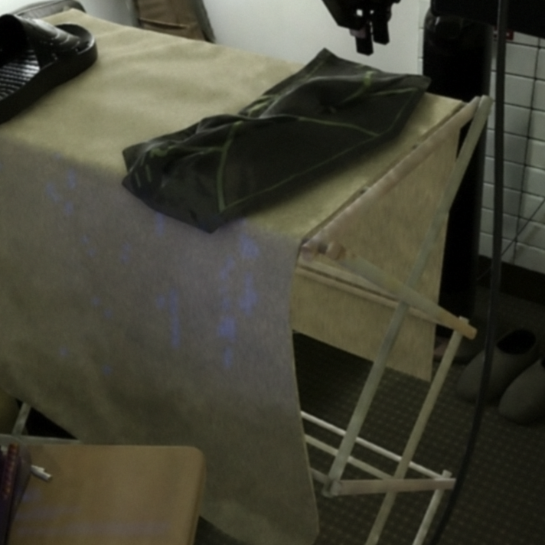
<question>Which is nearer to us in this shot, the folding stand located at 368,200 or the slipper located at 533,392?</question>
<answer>folding stand</answer>
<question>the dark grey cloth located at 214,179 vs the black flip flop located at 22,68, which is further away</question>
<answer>black flip flop</answer>
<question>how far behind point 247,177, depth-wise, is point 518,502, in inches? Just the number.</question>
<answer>36.2</answer>
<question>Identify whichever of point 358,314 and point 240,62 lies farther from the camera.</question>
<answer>point 358,314</answer>
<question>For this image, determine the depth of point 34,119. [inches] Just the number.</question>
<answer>41.1</answer>
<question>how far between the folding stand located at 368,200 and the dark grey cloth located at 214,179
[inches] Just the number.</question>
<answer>6.2</answer>
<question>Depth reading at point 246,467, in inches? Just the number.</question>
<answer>41.9</answer>
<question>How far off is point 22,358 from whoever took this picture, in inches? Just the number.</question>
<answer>50.1</answer>
